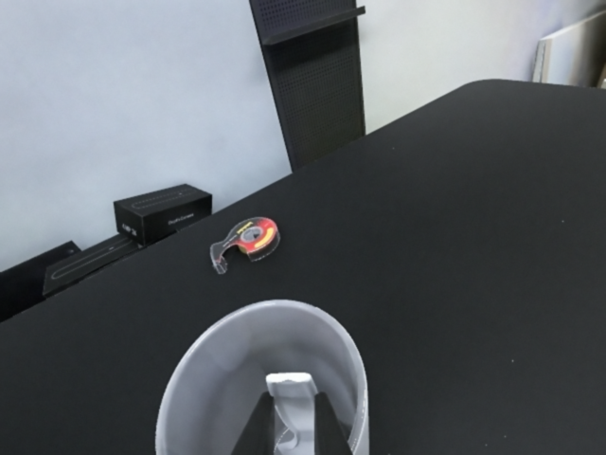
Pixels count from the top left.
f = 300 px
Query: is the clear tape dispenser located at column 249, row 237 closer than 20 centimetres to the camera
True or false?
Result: False.
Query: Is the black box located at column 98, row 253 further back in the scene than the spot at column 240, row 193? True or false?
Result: False.
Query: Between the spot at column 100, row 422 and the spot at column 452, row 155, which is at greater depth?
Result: spot at column 452, row 155
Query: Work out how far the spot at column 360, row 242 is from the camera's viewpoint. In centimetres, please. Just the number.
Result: 35.7
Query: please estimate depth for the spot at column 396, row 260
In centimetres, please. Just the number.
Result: 32.5
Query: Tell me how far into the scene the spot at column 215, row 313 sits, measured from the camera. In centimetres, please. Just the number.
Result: 31.9
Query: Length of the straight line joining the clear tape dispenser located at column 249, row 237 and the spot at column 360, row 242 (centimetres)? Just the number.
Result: 14.2
